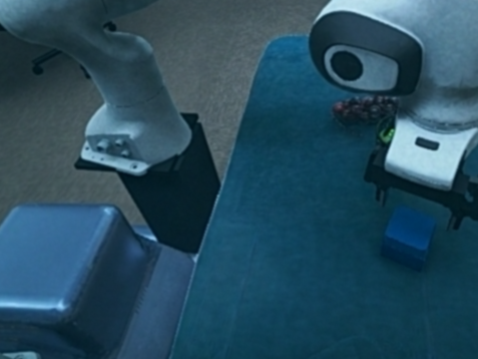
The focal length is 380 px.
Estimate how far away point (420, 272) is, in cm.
56.4
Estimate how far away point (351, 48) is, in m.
0.33
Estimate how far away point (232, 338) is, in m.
0.52
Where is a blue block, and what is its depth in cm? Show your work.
Position in the image: (395, 247)
Endpoints: (399, 263), (416, 210)
Span in pixels = √((416 − 399)² + (263 − 210)²) = 56 px
True span ≈ 8.4 cm
Depth = focal length × true span ÷ span in pixels = 380 × 8.4 ÷ 56 = 57.0 cm
